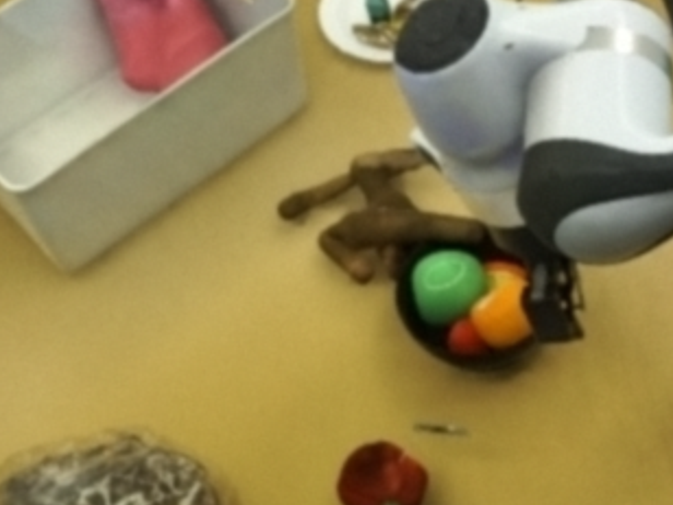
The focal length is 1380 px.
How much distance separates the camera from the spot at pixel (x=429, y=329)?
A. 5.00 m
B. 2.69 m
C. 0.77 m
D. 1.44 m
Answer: D
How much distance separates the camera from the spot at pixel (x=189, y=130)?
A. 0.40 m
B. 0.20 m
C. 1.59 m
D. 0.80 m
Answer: C
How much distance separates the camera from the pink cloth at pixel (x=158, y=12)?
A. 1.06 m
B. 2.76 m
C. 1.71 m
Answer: C
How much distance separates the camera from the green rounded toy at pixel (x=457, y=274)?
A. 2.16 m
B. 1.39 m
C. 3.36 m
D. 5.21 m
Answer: B
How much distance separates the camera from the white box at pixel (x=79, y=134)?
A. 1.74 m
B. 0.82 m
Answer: A
